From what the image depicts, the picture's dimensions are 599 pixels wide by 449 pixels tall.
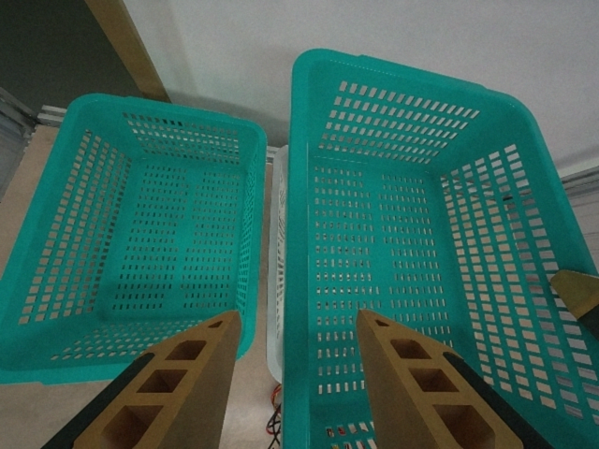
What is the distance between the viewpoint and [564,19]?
25.1 cm

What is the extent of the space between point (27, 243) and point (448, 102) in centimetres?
48.3

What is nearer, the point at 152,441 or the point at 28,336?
the point at 152,441

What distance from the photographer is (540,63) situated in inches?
11.82

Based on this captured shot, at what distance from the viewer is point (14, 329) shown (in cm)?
20.2

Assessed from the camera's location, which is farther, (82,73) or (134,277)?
(82,73)

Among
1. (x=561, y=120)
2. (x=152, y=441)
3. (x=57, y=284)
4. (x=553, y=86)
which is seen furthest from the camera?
(x=561, y=120)

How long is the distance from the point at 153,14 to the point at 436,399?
1.564ft

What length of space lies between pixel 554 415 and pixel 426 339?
229mm

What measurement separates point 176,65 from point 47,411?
550 millimetres

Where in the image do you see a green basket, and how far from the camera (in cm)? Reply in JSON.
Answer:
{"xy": [305, 134], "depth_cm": 13.7}

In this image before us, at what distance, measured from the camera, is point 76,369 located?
19.6 centimetres

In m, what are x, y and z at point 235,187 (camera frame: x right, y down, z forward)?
(-0.130, -0.075, 0.388)

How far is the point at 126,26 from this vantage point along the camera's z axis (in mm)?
288

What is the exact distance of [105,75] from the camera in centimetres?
116.1

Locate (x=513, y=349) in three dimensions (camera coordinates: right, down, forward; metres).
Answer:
(0.214, 0.125, 0.192)

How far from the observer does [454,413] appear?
5.4 cm

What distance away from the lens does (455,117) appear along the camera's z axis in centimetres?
21.6
